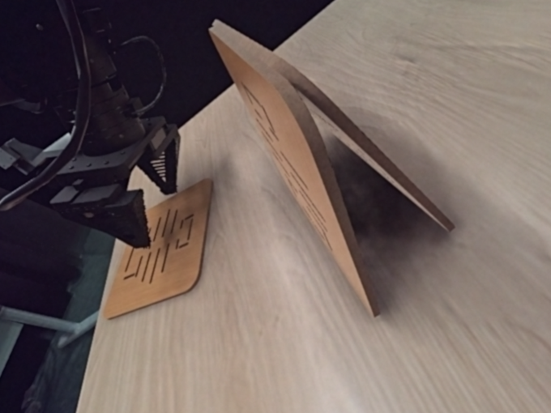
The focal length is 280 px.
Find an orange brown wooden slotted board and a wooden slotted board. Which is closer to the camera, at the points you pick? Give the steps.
Orange brown wooden slotted board: pixel (311, 100), depth ≈ 7.8 cm
Wooden slotted board: pixel (172, 250), depth ≈ 29.4 cm
Comparison: 7.8 < 29.4
Answer: orange brown wooden slotted board
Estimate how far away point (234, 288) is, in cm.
22.4
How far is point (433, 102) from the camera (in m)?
0.217
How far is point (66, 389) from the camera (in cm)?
135.4
